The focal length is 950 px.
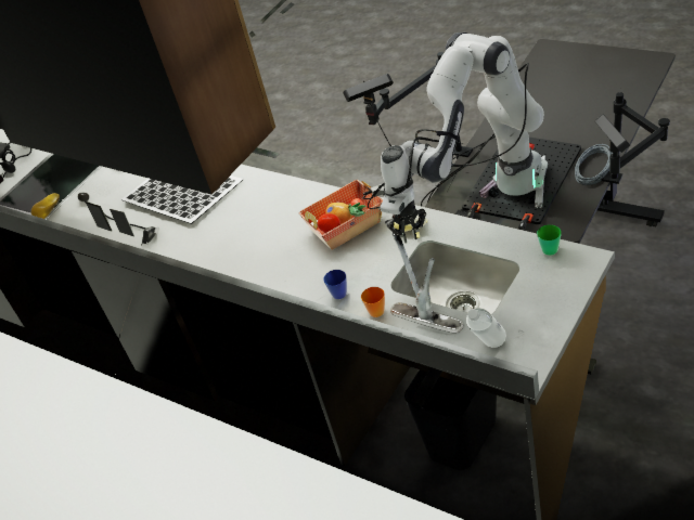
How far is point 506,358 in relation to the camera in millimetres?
2886

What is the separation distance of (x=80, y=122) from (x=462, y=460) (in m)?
1.849

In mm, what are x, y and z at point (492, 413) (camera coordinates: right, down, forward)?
(569, 599, 3706)

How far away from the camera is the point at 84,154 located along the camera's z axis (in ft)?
10.413

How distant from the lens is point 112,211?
3.339 m

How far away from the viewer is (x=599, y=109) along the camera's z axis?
3780 millimetres

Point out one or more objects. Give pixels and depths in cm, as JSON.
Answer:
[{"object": "water bottle", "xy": [489, 327], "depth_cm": 273.7}, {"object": "green plastic cup", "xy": [550, 247], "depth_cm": 312.9}, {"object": "orange plastic cup", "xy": [376, 303], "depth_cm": 305.3}]

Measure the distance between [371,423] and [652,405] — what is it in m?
1.109

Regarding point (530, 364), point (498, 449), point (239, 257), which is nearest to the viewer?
point (530, 364)

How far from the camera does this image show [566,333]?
2.912 meters

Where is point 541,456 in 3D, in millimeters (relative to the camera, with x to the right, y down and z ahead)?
(625, 632, 3050)

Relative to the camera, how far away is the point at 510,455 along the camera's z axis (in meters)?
3.657

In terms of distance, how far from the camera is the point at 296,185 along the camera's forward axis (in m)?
3.709

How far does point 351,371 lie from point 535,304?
0.883 meters

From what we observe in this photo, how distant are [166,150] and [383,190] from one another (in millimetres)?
691

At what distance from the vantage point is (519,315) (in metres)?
2.999

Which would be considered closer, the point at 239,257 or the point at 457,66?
the point at 457,66

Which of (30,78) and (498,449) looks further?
(498,449)
